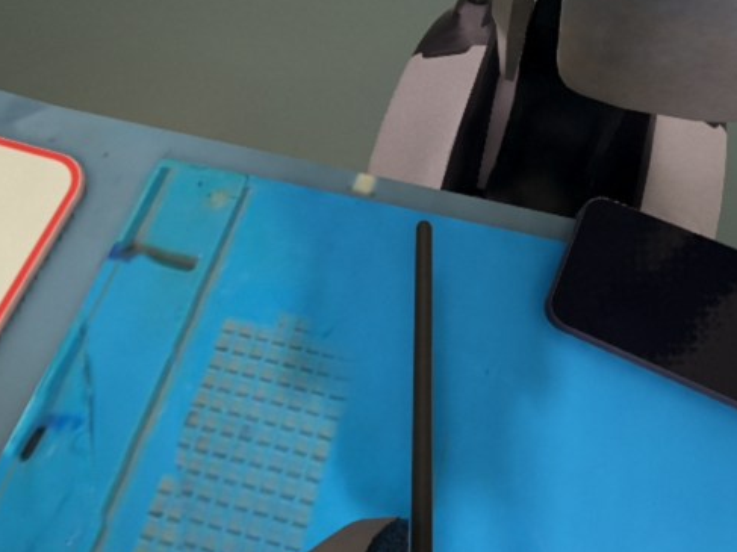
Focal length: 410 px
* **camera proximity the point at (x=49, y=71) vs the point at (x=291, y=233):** The point at (x=291, y=233).
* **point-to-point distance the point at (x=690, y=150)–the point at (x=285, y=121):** 97.1 centimeters.
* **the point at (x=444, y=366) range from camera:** 18.1 centimeters.
